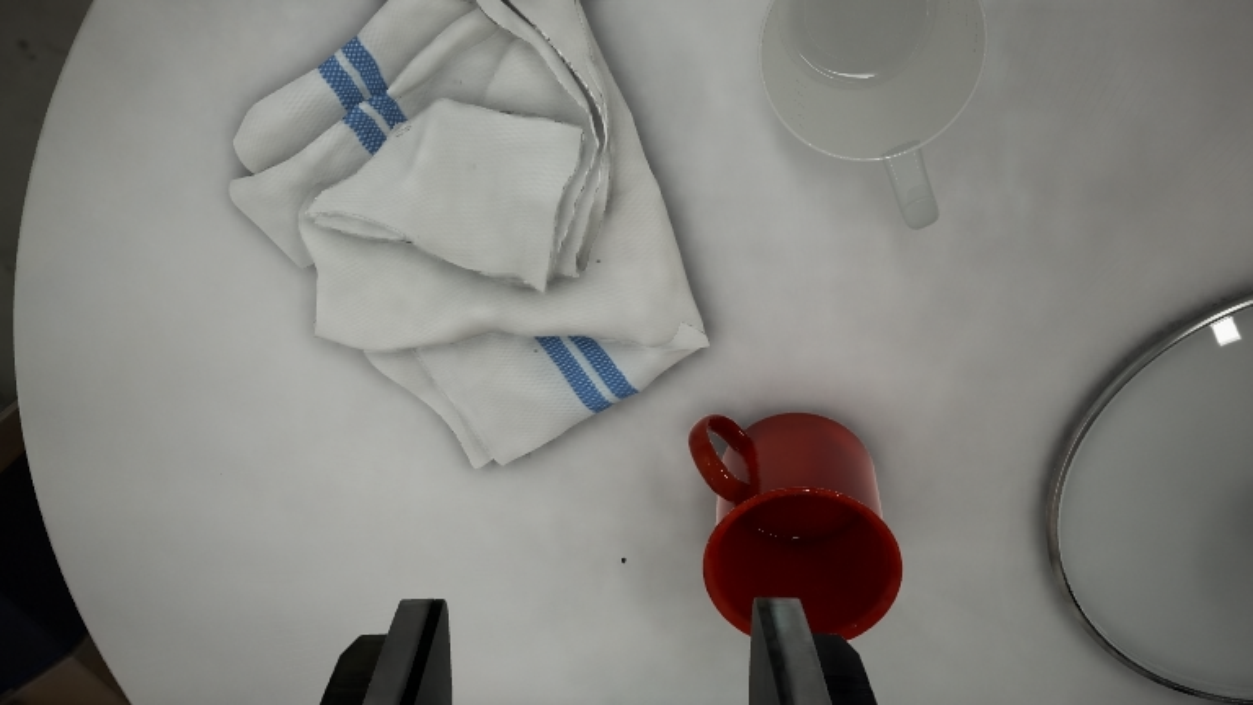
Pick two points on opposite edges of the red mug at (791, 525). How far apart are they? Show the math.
True size ≈ 7.7 cm
Edges: (710, 535), (882, 516)
Apparent size = √((882 - 710)² + (535 - 516)²) = 173 px
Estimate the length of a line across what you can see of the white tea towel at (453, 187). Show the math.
True size ≈ 21.0 cm
Edges: (364, 26), (582, 419)
Apparent size = √((582 - 364)² + (419 - 26)²) = 449 px
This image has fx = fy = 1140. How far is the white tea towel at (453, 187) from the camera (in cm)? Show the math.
Depth = focal length × true size / apparent size = 1140 × 21.0 / 449 = 53.3 cm
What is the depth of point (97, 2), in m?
0.52
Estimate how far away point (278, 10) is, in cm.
51.2
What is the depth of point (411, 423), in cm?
60.2
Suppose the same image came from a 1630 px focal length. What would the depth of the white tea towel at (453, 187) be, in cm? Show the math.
Depth = focal length × true size / apparent size = 1630 × 21.0 / 449 = 76.2 cm
